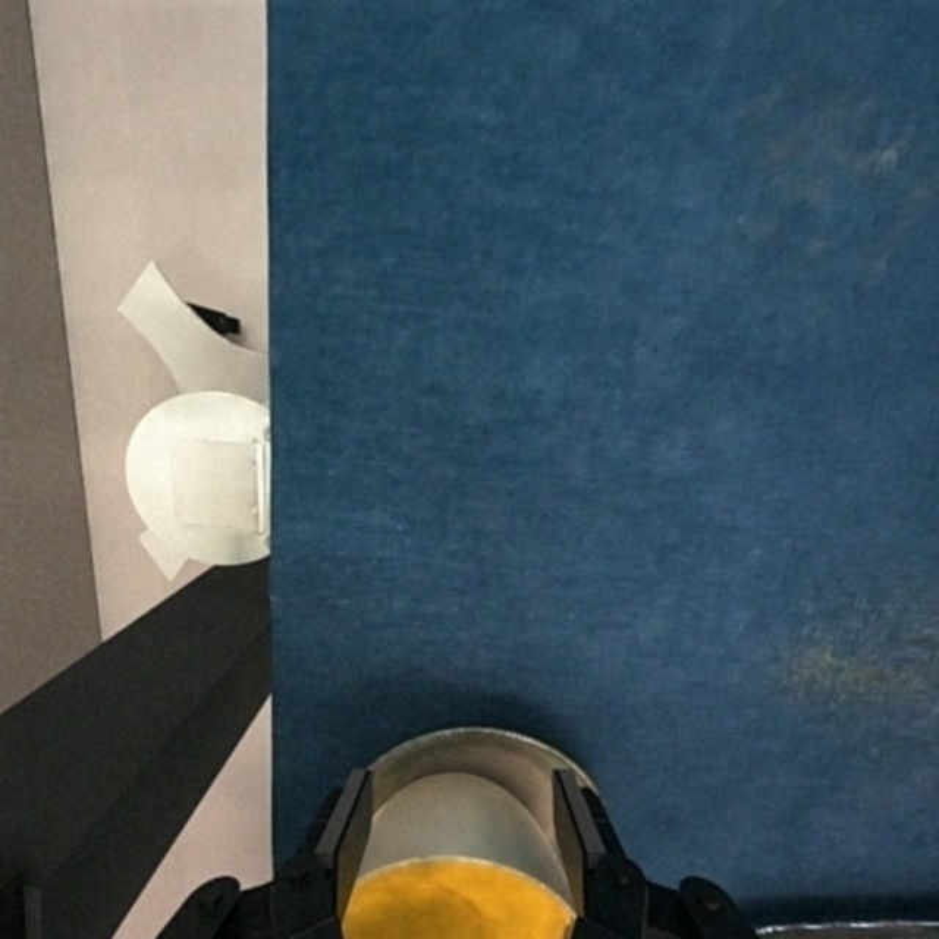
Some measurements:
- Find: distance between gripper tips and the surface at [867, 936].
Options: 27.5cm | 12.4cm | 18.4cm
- 27.5cm
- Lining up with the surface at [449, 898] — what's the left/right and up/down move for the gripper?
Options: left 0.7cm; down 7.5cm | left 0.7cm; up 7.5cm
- left 0.7cm; down 7.5cm
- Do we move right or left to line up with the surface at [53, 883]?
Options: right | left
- left
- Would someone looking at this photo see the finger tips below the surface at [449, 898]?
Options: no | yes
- no
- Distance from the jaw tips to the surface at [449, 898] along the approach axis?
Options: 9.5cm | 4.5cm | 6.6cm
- 4.5cm
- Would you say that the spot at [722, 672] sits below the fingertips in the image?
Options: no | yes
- no
